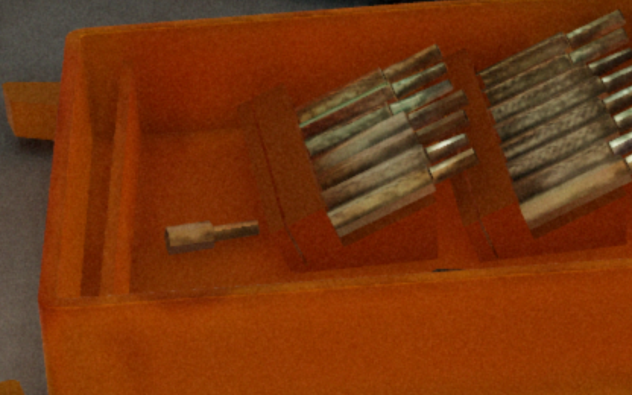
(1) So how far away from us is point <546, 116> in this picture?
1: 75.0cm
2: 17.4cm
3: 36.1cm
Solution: 3
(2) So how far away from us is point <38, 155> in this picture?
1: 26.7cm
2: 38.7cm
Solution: 2
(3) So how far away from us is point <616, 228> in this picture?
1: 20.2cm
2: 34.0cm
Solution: 2
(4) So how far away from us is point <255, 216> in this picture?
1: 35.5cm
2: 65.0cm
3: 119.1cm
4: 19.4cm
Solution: 1
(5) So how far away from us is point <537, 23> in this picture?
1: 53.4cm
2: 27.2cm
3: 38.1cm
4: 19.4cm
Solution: 3
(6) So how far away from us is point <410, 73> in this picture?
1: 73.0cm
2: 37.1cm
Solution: 2
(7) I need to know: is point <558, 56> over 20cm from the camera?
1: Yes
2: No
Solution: 1
